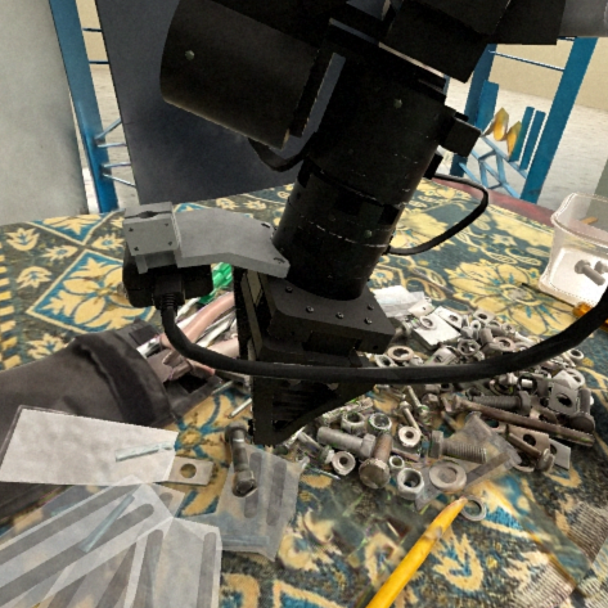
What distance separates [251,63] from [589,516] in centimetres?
33.9

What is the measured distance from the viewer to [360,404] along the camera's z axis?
1.224 feet

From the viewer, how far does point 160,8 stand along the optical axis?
903mm

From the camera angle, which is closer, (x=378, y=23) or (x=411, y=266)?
(x=378, y=23)

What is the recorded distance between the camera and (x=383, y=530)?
0.978 ft

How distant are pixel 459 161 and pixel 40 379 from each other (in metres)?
1.627

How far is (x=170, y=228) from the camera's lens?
19.8 cm

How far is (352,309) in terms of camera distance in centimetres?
23.8

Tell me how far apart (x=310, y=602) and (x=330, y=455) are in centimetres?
8.9

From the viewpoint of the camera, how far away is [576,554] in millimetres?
290

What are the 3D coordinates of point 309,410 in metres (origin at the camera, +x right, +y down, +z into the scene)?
(0.003, 0.057, 0.261)

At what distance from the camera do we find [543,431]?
14.24 inches

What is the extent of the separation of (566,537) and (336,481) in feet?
0.488

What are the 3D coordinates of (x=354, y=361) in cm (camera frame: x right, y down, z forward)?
(2.5, 2.8, 23.3)

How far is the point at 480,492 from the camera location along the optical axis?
0.323 m

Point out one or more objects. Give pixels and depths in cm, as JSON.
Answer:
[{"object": "small bag", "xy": [172, 568], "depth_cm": 26.8}, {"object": "dark grey bolt", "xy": [241, 474], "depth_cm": 29.9}]

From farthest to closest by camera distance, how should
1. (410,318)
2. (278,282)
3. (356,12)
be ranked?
(410,318)
(278,282)
(356,12)

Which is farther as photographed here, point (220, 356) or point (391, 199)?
point (391, 199)
